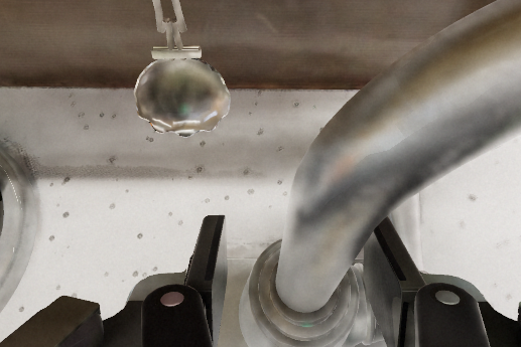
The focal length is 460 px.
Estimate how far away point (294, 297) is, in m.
0.132
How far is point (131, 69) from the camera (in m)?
0.282
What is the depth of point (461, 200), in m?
0.247
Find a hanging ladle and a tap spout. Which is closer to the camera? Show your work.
Hanging ladle: pixel (177, 83), depth ≈ 19.1 cm
Tap spout: pixel (507, 57), depth ≈ 5.7 cm
Comparison: 5.7 < 19.1
Closer to the camera: tap spout
